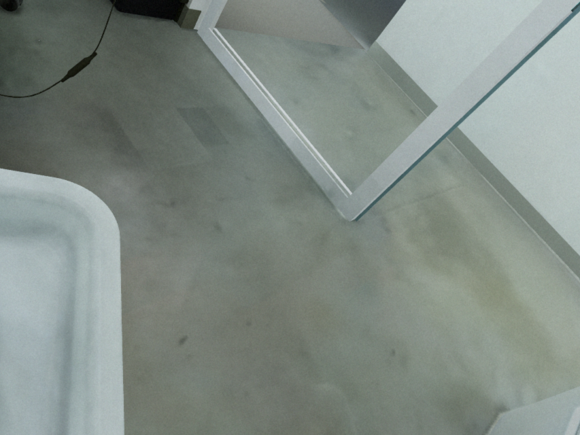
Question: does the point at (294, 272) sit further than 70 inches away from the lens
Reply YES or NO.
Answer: NO.

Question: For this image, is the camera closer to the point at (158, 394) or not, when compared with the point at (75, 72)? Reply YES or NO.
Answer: NO.

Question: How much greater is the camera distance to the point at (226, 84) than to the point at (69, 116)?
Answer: 23.7 inches.

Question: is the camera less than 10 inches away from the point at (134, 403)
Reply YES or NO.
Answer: NO.

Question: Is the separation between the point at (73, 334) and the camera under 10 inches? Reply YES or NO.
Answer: YES.

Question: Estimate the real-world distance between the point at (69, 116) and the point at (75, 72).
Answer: 20.7 inches.

